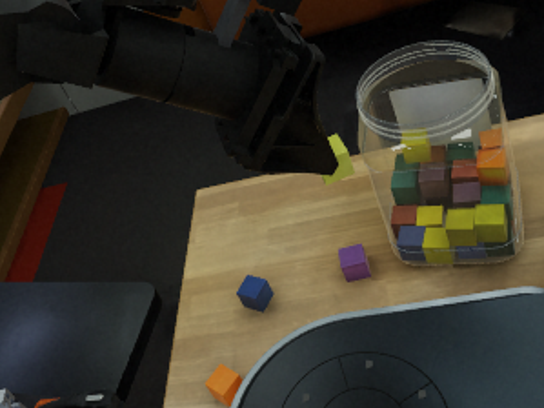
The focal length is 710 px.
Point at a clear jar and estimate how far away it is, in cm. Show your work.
Location: (437, 212)
Edge pixels: (415, 43), (458, 263)
Apparent size = √((458 − 415)² + (263 − 43)²) = 224 px
True size ≈ 21.6 cm
Depth = focal length × true size ÷ apparent size = 710 × 21.6 ÷ 224 = 68.5 cm
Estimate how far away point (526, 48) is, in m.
2.013
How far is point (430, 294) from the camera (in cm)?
68.8
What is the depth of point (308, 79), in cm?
50.2
